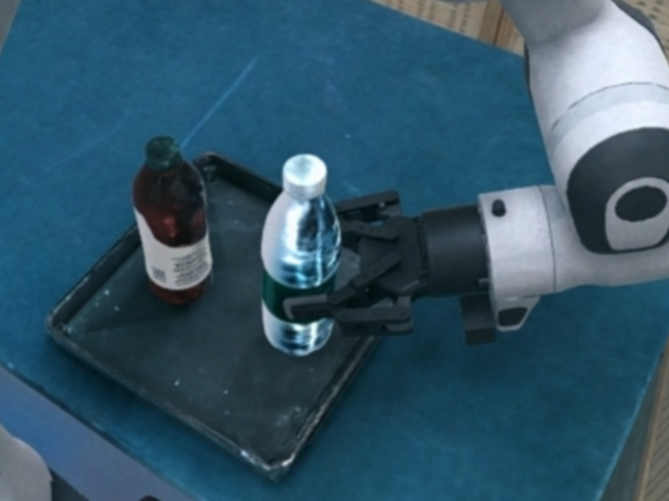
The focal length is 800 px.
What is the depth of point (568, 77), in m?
0.577
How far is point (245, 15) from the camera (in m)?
1.104
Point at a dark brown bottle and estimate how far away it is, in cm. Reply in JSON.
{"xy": [182, 195], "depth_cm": 69.9}
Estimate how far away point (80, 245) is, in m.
0.871
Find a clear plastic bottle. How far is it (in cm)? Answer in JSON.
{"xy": [316, 247], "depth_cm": 62.9}
